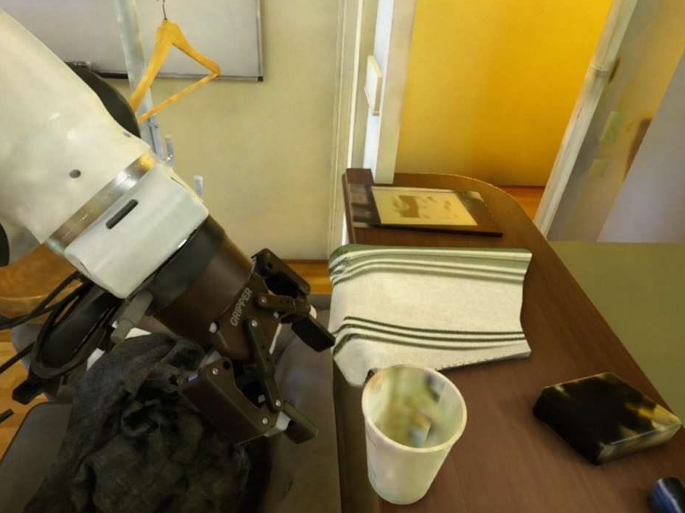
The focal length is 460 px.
distance camera the striped towel at x=445, y=333
Give it in meters. -> Approximately 0.593m.
Say the depth of point x=317, y=470. Give it in meters. -> Approximately 0.828m.
Tell me if the wooden clothes hanger at x=172, y=31 is beyond 2m from the camera. Answer yes or no. -> No.
If I'm looking through this camera, how far away is the white cup at x=415, y=440, in meters? -> Approximately 0.458m.
In this picture, how far from the camera is point x=184, y=27, in meters? -> Approximately 1.793m.
Depth check: is point x=168, y=458 in front of point x=21, y=451 from the camera's point of view? Answer yes or no. -> Yes.
